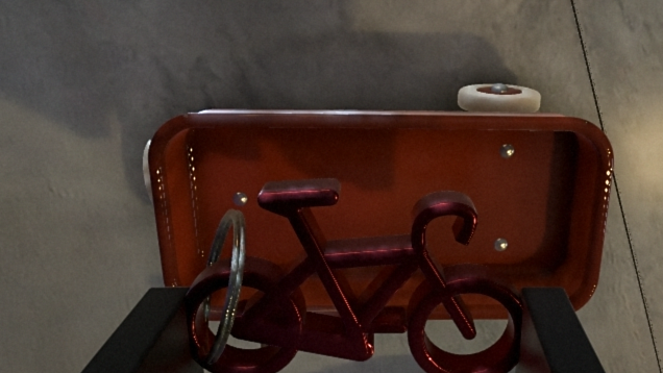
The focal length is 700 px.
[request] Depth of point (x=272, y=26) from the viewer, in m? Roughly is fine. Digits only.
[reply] 0.19
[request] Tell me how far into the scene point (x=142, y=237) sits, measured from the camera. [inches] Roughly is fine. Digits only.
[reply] 8
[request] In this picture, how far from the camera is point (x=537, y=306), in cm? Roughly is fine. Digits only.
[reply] 11
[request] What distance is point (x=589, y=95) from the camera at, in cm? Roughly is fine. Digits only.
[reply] 19
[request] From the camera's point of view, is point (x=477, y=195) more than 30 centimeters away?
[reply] no
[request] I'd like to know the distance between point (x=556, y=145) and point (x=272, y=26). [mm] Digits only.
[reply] 78
